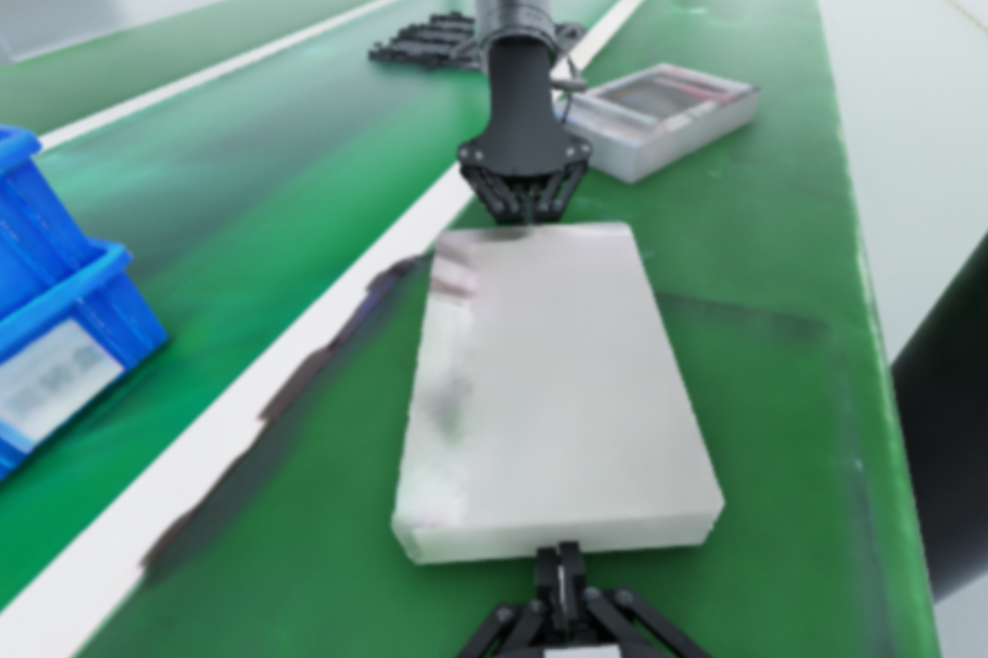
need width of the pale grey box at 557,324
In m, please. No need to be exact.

0.12 m

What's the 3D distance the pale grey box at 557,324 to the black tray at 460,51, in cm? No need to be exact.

58 cm

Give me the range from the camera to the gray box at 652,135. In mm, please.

420 mm

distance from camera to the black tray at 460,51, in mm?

674 mm

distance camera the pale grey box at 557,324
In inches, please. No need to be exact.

10 in

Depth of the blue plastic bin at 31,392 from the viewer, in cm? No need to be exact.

23 cm

